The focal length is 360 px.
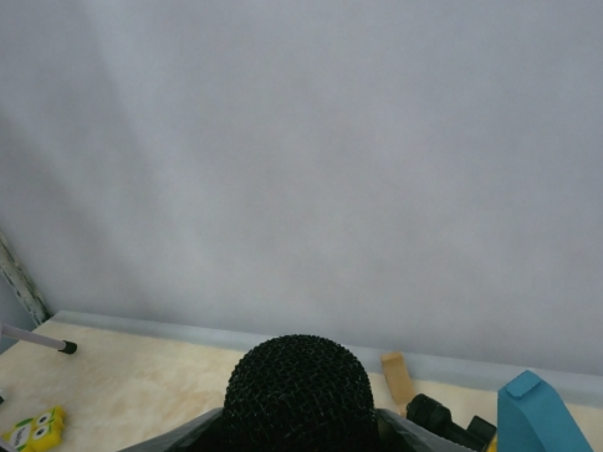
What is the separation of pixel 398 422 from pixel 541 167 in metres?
0.28

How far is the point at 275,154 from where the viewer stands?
0.39 meters

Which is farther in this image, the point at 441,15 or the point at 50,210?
the point at 50,210

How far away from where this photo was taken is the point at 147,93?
40.7 cm

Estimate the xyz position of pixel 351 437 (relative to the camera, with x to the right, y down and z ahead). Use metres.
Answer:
(0.012, 0.050, 0.087)

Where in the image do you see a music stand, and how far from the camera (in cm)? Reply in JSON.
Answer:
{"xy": [69, 347], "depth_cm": 58.4}

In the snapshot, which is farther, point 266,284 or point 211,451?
point 266,284

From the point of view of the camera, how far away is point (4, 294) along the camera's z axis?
706 millimetres

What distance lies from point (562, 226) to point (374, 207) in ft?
0.54

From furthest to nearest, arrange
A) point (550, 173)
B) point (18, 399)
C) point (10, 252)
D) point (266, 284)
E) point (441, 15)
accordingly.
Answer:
point (10, 252) → point (18, 399) → point (266, 284) → point (550, 173) → point (441, 15)

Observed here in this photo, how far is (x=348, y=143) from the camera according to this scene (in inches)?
13.77

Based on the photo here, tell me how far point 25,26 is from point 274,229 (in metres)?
0.38

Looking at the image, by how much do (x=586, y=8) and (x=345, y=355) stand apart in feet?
0.97

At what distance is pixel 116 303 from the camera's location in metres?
0.65

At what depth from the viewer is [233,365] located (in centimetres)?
49.8

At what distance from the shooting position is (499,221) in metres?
0.33

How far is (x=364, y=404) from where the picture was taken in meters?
0.09

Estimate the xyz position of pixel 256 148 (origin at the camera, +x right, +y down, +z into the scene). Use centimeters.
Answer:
(-4.8, -8.4, 39.0)
